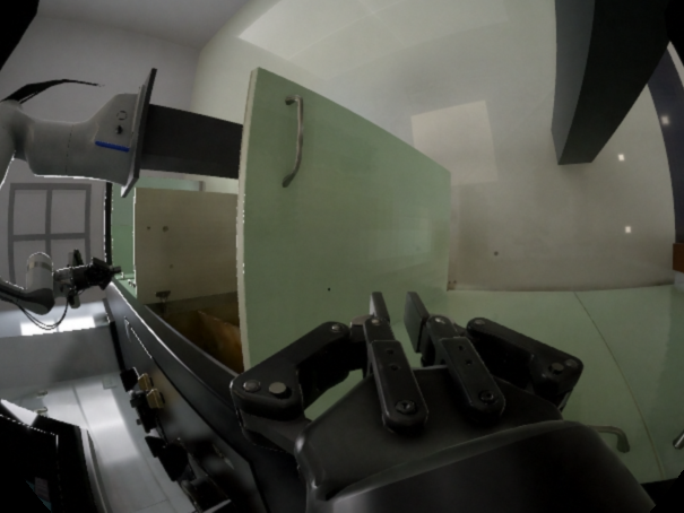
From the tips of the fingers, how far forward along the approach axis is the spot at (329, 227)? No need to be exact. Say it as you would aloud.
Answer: Eight inches
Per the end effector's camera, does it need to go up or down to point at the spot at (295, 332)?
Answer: Down
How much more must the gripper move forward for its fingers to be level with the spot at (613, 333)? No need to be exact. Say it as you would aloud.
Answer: Four inches
